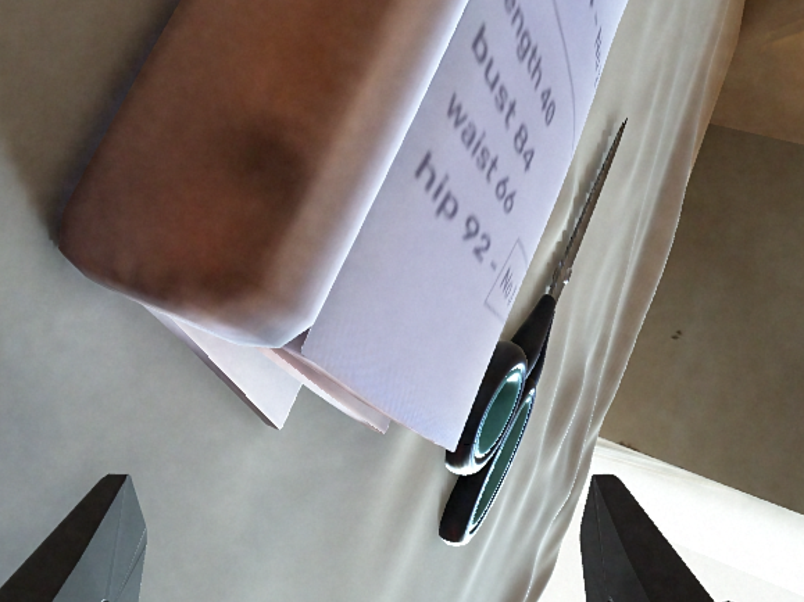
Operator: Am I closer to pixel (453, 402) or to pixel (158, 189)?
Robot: pixel (158, 189)
